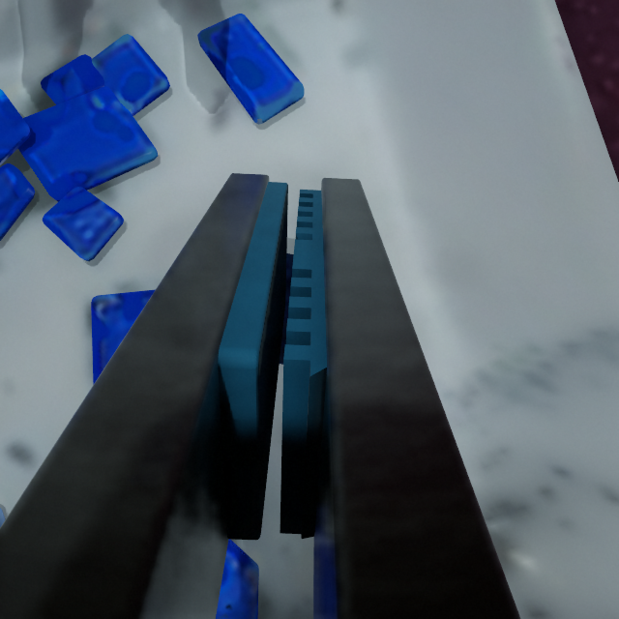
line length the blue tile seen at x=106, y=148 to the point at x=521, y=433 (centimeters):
8.6
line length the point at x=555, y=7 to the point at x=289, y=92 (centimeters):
4.5
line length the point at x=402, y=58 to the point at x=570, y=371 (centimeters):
6.1
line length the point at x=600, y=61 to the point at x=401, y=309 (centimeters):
9.4
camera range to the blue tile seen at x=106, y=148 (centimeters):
9.1
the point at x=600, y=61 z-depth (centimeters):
10.3
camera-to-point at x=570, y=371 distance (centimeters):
7.8
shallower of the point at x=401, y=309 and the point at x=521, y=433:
point at x=401, y=309
